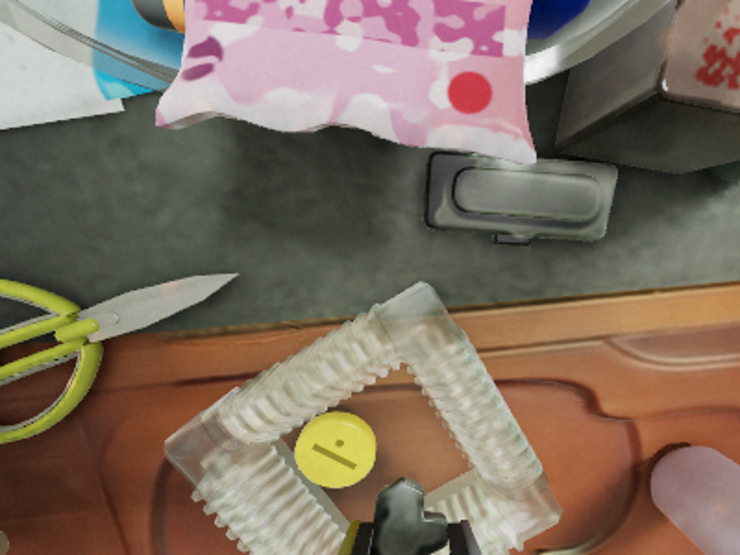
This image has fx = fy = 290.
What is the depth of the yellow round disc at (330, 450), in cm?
16.5
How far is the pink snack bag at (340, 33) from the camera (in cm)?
6.9
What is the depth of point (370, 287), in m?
0.17
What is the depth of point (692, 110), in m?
0.10
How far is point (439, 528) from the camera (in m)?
0.15
